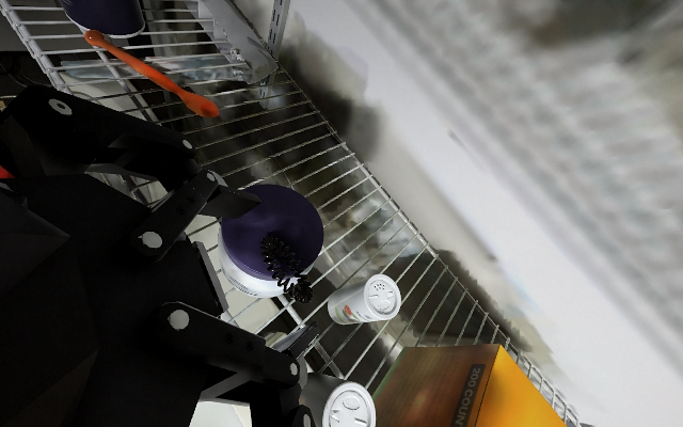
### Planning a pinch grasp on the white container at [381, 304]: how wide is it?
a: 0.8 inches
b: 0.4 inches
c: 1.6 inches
c

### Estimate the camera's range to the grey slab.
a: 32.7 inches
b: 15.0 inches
b

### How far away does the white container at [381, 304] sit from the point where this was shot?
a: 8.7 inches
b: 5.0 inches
a

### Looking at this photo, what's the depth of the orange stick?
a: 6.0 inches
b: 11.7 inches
b

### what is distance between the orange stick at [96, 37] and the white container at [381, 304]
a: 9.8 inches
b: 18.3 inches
b

